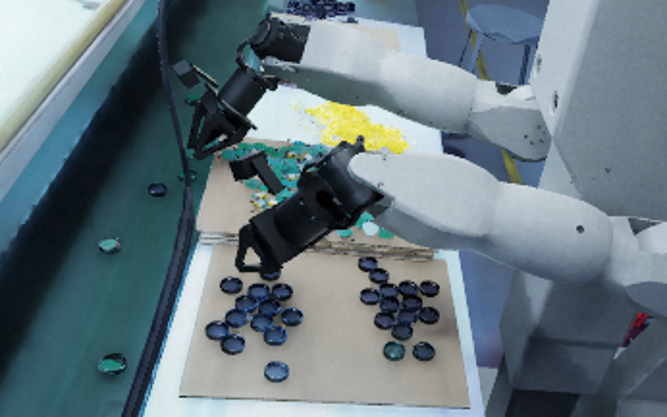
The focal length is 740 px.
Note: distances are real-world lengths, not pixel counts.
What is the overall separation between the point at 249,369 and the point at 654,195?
0.578 meters

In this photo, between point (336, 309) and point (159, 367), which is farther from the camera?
point (336, 309)

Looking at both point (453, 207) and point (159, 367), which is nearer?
point (453, 207)

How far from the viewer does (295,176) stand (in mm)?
1249

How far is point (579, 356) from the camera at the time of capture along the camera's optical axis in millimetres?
1135

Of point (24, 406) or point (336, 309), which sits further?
point (336, 309)

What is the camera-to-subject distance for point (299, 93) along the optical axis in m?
1.596

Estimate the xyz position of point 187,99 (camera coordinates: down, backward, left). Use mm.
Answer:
(-206, -1510, 275)

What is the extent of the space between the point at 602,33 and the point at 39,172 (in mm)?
890

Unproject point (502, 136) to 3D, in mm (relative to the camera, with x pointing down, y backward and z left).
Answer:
(-119, -1201, -277)

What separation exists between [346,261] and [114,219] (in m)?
0.355

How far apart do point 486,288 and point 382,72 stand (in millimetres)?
1231

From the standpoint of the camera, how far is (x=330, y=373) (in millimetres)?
918

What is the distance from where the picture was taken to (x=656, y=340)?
121.5cm

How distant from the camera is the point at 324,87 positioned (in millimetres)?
1208

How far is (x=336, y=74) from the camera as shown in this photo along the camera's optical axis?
116.8cm

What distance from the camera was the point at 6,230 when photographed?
1.128m
